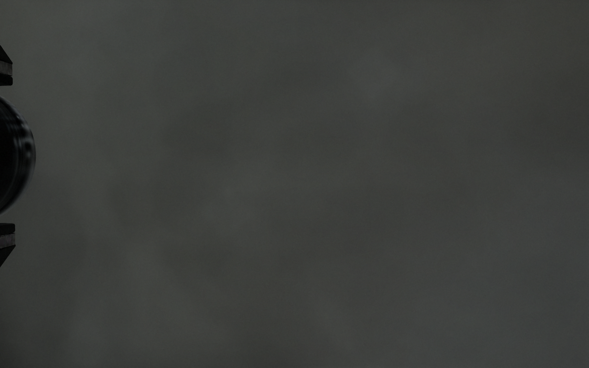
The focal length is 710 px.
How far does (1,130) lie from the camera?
152 millimetres

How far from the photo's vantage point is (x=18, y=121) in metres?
0.16

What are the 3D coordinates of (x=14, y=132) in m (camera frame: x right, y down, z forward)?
(-0.062, -0.011, 0.157)

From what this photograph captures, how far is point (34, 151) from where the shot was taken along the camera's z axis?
163mm

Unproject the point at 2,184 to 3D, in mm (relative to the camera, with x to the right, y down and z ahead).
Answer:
(-63, 0, 153)

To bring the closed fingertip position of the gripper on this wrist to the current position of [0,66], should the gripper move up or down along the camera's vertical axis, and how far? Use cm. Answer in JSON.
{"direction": "up", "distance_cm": 1.9}

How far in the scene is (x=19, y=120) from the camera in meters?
0.16

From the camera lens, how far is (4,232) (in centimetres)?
15.7

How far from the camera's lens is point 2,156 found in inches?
5.94

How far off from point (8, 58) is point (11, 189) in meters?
0.03

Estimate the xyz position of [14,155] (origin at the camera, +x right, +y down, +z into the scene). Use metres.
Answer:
(-0.061, -0.006, 0.155)

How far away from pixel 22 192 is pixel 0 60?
0.03 metres

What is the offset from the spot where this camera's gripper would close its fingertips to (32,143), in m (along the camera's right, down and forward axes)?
(0.017, -0.003, 0.000)

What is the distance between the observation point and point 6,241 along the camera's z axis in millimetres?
157

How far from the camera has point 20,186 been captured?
0.527 ft

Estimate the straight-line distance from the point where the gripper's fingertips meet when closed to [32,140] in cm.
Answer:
1.7

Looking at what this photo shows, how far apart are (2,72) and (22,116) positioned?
0.01 m

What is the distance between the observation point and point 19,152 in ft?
0.52
